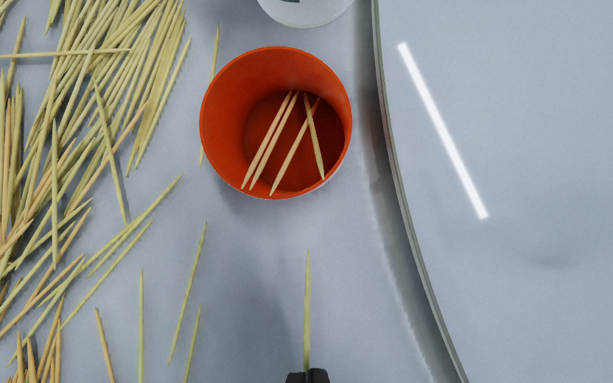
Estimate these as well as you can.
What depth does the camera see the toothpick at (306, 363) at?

102 mm

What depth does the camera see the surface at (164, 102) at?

156 mm

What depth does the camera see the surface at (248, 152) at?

152 mm

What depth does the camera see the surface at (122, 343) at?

161 mm

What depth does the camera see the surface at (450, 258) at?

120 mm

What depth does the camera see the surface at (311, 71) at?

119 mm

